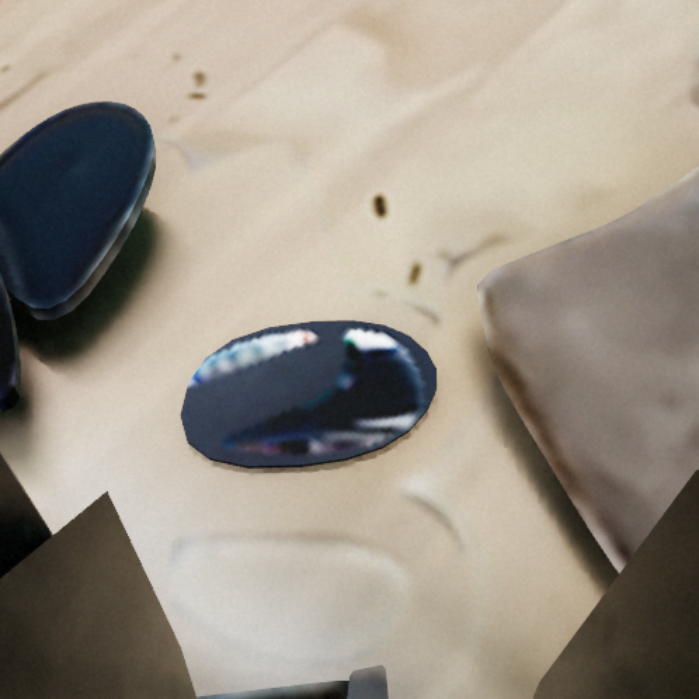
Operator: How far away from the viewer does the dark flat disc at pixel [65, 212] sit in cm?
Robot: Maybe 14.3 cm.
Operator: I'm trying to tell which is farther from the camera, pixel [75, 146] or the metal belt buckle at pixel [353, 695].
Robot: That's pixel [75, 146].
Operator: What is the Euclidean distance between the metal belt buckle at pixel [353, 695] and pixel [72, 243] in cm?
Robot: They're about 8.5 cm apart.
